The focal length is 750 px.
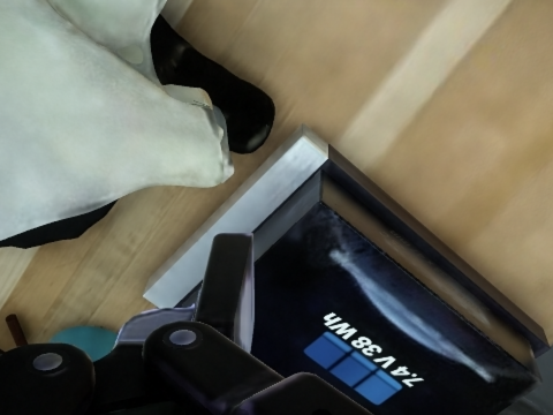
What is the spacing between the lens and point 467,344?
1.362ft

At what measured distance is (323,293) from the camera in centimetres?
40.5

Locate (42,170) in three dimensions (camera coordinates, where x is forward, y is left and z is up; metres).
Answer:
(0.253, 0.079, 0.013)

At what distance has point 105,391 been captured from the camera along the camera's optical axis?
107 millimetres

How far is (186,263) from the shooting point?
449 millimetres

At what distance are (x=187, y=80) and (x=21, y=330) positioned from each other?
0.227 m

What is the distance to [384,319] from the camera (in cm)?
41.1

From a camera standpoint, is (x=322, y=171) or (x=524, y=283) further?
(x=524, y=283)

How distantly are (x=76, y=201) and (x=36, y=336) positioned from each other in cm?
29.2

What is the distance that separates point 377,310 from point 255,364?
0.312m

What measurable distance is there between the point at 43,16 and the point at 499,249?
0.296m

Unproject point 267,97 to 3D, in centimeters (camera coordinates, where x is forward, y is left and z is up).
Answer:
(40.3, 0.5, 5.9)

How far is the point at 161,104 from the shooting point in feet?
0.924

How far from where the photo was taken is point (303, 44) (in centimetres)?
39.7

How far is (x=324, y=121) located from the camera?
0.418 meters

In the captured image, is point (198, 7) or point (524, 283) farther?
point (524, 283)

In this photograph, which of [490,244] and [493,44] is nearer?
[493,44]
